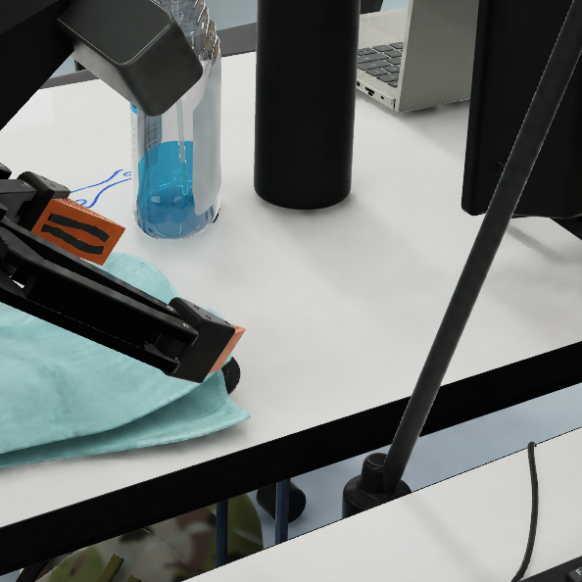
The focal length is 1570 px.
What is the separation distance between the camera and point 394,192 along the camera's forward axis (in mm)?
1247

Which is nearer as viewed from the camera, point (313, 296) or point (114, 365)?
point (114, 365)

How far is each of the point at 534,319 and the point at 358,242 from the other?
162mm

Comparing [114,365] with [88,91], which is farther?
[88,91]

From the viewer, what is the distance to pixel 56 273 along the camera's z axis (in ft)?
2.26

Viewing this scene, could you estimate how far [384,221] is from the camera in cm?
119.7

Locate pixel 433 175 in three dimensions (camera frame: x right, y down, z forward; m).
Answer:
(0.116, -0.094, 1.279)

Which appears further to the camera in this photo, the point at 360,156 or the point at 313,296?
the point at 360,156

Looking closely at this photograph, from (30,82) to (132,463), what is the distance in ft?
0.95

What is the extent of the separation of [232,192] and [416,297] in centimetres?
21.7

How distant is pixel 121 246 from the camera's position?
1145 millimetres

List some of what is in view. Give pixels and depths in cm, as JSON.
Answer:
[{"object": "black flask", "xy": [286, 159], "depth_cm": 118.8}]

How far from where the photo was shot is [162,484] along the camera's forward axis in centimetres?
88.6

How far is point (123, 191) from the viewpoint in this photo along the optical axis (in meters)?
1.23

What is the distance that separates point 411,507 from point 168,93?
0.30 metres

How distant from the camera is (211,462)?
2.953ft

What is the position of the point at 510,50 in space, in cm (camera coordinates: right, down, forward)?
(14.8, -16.2, 105.4)

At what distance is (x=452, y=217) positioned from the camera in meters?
1.21
